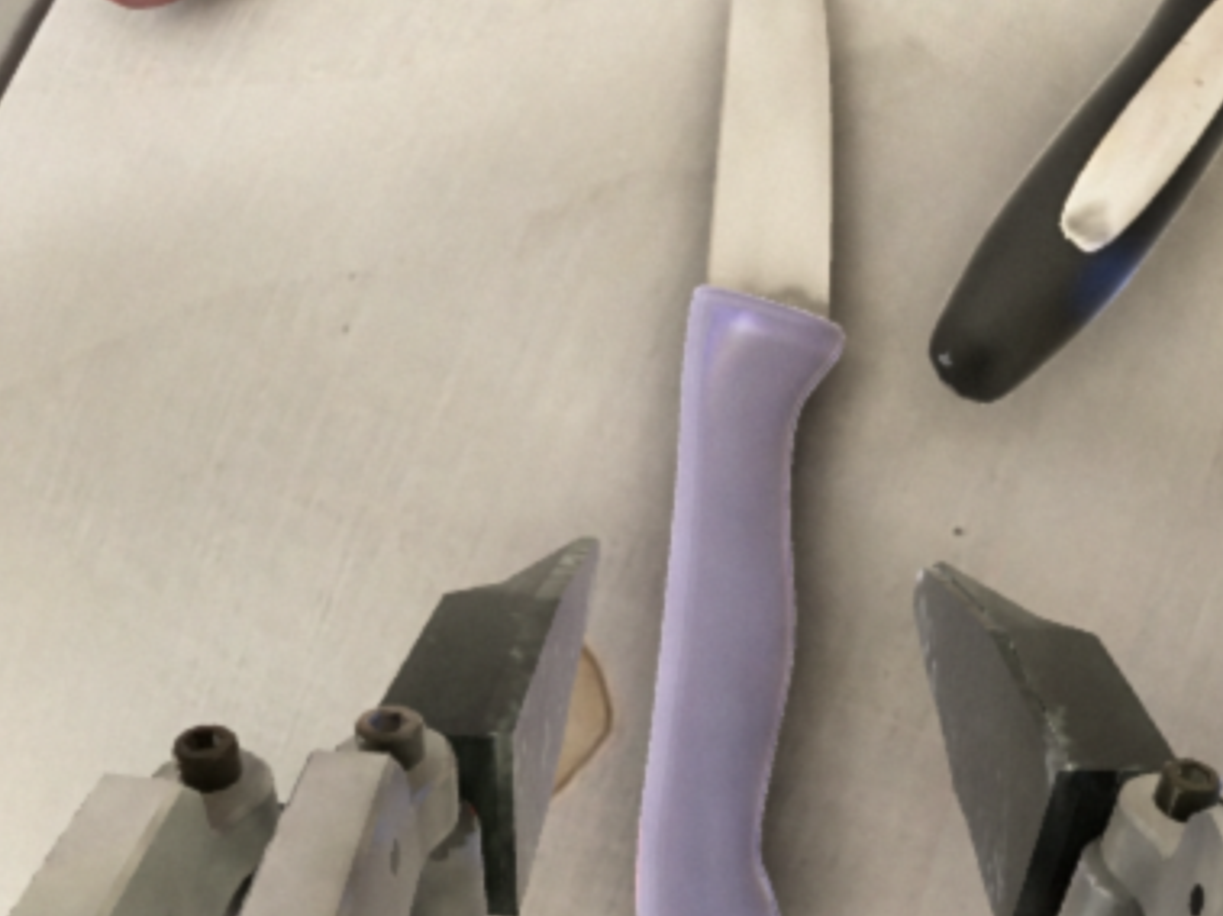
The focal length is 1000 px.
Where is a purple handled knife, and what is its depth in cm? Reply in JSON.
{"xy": [688, 843], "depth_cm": 15.2}
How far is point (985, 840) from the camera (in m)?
0.094
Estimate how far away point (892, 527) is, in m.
0.171
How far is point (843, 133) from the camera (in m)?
0.171
